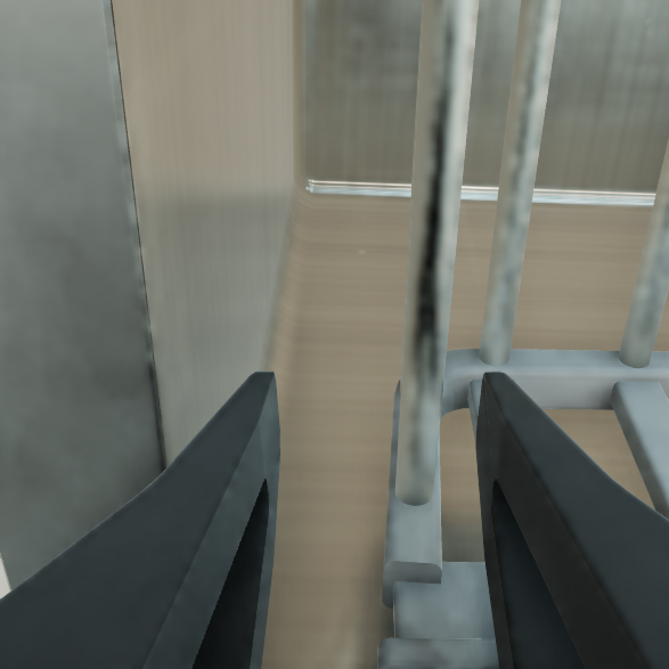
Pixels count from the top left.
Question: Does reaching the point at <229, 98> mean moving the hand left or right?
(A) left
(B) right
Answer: (A) left

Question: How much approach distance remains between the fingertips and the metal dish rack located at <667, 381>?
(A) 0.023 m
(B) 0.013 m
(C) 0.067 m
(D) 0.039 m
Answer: (D) 0.039 m

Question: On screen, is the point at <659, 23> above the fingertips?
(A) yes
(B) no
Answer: (A) yes

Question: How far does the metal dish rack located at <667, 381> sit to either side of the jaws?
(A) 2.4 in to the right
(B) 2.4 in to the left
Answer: (A) 2.4 in to the right

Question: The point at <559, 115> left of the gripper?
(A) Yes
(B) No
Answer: (B) No

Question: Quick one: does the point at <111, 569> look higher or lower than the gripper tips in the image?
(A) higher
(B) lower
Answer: (B) lower

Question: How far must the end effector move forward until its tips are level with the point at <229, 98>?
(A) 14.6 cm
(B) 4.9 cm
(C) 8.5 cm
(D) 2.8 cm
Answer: (B) 4.9 cm

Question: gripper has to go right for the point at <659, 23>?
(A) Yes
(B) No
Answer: (A) Yes

